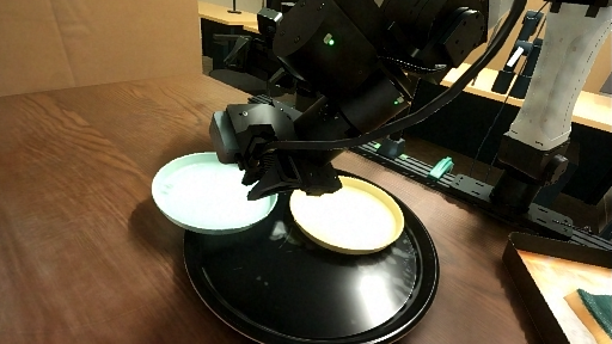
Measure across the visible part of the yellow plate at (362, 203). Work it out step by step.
Physical size ≈ 18.4 cm
Edges: (290, 199), (401, 231)
Apparent size = sqrt((401 - 290)^2 + (231 - 199)^2) = 116 px
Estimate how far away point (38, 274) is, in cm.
35.2
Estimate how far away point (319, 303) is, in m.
0.36
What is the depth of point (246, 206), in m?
0.47
